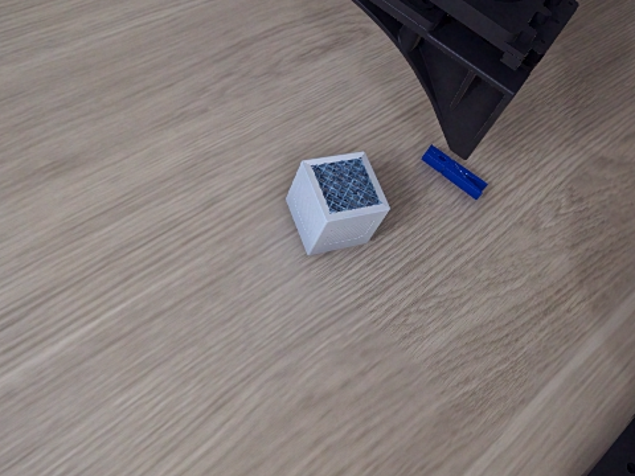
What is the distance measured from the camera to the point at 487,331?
1.316 ft

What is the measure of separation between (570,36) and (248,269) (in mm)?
352

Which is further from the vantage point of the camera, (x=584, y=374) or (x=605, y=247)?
(x=605, y=247)

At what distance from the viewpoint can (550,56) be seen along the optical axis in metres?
0.54

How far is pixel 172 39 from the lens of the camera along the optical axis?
44.4 centimetres

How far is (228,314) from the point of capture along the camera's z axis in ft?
1.19

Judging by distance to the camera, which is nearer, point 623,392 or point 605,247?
point 623,392

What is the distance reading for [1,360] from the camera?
1.063ft

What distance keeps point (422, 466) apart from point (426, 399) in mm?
35

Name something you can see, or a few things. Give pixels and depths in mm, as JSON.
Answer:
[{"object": "white crate", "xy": [323, 177], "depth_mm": 375}, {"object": "blue peg", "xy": [451, 172], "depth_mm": 442}]

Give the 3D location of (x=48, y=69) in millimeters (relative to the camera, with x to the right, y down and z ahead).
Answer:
(-154, -96, 407)

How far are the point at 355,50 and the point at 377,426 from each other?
0.26 meters

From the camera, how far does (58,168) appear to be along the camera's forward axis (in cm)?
37.9

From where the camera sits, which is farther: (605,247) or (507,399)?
(605,247)

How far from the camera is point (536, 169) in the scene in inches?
18.71

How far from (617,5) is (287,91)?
0.34 meters

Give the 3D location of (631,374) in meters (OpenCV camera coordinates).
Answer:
(0.189, 0.082, 0.413)

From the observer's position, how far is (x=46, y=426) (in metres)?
0.32
